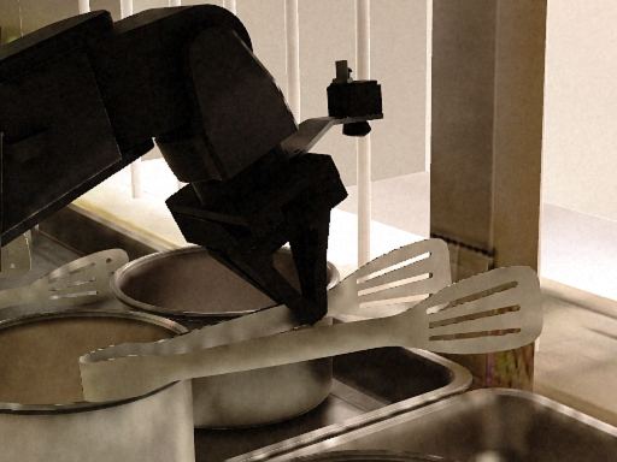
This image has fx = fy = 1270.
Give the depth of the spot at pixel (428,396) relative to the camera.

About 35.1 inches.

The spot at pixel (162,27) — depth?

About 26.4 inches.

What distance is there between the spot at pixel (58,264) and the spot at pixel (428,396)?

About 22.3 inches.

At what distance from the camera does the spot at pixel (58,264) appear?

About 52.4 inches.

